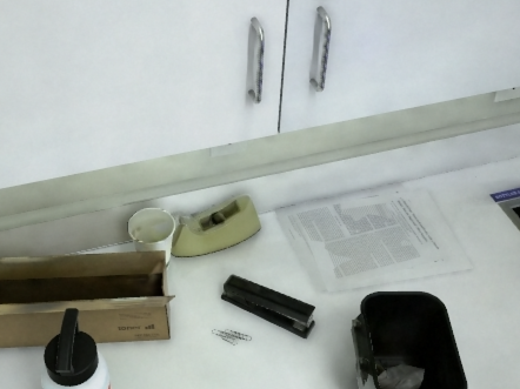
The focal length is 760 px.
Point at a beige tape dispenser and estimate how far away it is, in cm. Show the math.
Location: (227, 235)
Edges: (206, 210), (220, 250)
Size in pixels = √((220 - 206)² + (250 - 210)²) = 42 px
Physical size ≈ 8.0 cm
Distance from the camera = focal length · physical size / size in pixels = 760 · 8.0 / 42 = 144.8 cm
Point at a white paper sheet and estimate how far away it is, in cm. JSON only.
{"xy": [414, 228], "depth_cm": 148.6}
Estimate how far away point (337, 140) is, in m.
1.501
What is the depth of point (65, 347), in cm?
96.1
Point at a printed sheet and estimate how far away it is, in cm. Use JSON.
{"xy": [326, 259], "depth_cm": 143.0}
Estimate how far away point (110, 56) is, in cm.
84.2
